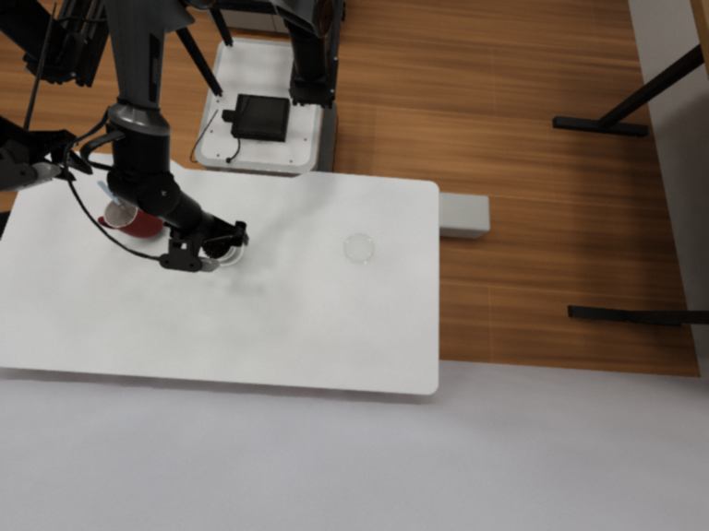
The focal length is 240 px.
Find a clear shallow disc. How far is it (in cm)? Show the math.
Location: (362, 253)
Edge pixels: (343, 248), (375, 248)
Size in pixels = 375 − 343 = 32 px
Real size ≈ 8.9 cm
Distance = focal length × real size ÷ size in pixels = 240 × 8.9 ÷ 32 = 66.8 cm
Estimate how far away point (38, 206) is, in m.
0.659
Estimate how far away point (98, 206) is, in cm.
66.4
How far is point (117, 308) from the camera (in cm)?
61.5
